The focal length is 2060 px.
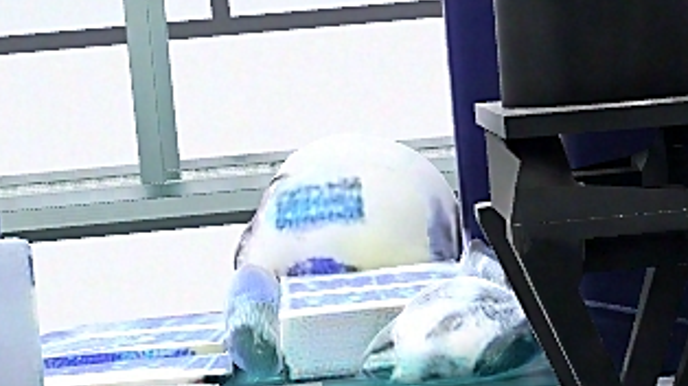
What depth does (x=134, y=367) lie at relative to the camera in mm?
1265

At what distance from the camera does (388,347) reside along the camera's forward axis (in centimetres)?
114.8

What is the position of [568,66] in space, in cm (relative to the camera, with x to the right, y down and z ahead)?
(5.9, -3.3, 53.7)

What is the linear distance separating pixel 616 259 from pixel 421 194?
2.904 feet

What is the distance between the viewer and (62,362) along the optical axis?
4.270ft

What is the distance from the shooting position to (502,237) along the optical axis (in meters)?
0.60

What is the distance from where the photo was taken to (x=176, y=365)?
4.140 feet

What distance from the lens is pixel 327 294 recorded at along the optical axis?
4.207ft

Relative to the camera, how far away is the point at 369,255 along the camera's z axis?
139.6cm

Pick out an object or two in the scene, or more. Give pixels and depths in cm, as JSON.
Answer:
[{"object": "white plastic bag", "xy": [312, 297], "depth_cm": 127.9}]

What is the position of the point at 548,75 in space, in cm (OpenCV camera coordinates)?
(5.4, -3.1, 54.0)

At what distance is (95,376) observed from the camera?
1.24 metres
